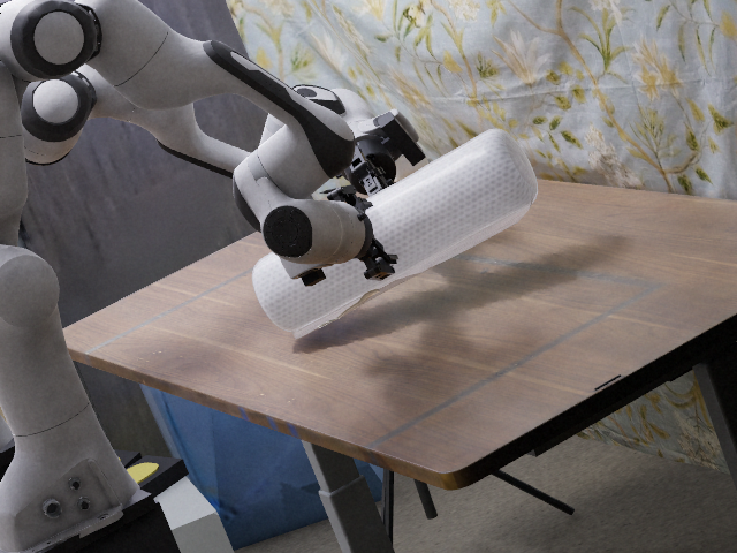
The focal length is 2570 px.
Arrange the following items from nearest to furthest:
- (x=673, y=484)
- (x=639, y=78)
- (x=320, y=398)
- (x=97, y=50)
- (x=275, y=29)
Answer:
(x=97, y=50), (x=320, y=398), (x=639, y=78), (x=275, y=29), (x=673, y=484)

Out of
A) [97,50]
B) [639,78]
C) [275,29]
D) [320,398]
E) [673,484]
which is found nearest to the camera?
[97,50]

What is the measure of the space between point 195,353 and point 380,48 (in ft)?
2.19

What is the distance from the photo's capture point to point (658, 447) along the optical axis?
4.26 metres

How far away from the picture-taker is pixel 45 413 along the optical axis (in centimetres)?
334.9

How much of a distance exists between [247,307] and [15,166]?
895 mm

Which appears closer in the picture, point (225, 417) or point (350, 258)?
point (350, 258)

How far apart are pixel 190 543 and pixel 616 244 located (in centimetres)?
156.8

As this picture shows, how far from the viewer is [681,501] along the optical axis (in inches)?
198.66

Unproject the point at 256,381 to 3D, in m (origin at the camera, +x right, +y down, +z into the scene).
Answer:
(-0.164, 0.154, 3.749)

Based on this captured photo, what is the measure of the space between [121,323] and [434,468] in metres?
1.30

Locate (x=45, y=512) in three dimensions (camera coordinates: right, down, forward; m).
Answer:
(-0.419, 0.306, 3.338)

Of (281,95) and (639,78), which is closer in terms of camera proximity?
(281,95)

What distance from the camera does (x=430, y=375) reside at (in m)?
3.49

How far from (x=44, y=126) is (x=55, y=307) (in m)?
0.58

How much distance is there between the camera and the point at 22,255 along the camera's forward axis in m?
3.26

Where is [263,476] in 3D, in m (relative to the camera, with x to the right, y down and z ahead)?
(-0.227, 0.431, 5.550)

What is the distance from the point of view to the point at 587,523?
16.775 feet

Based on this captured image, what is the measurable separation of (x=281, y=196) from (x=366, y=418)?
321mm

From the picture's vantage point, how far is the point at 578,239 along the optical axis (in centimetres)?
382.8

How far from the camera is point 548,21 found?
393.0 cm

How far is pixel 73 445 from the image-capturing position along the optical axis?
11.046 ft

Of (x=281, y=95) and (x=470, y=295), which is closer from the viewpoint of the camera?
(x=281, y=95)
